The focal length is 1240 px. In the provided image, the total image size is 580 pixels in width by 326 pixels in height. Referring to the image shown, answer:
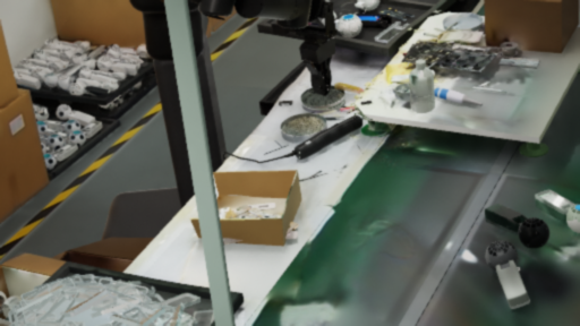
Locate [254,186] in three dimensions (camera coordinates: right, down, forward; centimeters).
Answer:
(-8.1, 5.3, 282.1)

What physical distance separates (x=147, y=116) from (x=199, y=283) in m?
2.36

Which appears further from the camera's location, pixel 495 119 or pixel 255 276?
pixel 495 119

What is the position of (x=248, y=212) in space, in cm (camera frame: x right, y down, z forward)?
(-9.3, 11.1, 278.6)

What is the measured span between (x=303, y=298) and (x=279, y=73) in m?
2.65

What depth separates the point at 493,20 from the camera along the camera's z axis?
312.9cm

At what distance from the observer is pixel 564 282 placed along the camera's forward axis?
2437mm

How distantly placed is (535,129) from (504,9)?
16.93 inches

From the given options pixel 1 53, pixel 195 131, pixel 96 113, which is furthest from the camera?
pixel 96 113

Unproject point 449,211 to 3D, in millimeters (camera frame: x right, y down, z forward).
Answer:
(347, 105, 2706)

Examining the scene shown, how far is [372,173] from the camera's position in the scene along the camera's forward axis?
9.446 ft

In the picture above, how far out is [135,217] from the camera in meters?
3.74

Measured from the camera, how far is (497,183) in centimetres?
277.7

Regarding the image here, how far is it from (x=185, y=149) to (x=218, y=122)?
126mm

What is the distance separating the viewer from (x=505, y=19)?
3113 mm

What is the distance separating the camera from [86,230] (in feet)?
13.76

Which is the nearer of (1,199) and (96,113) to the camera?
(1,199)

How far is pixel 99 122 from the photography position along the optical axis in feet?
15.63

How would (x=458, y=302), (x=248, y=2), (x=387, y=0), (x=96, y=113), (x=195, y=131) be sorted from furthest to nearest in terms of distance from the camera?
(x=96, y=113) > (x=387, y=0) > (x=248, y=2) > (x=458, y=302) > (x=195, y=131)

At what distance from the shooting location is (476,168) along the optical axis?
9.340ft

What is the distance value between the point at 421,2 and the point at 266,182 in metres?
0.92

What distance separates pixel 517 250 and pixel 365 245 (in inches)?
12.50
